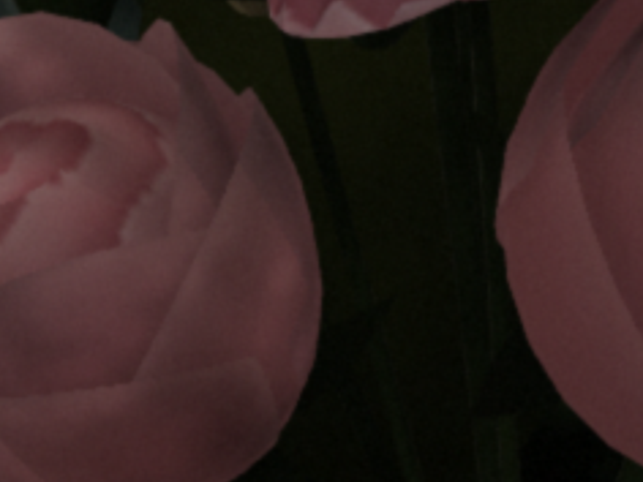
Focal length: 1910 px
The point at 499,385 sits 10.3 cm from the camera.
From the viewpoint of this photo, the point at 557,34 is 15.5 cm away.
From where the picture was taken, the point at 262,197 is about 10.4 cm away.
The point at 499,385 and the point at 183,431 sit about 1.7 cm from each other.
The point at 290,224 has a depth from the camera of 10.7 cm.
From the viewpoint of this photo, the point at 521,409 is 10.4 cm away.
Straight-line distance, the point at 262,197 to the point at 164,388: 1.1 cm.
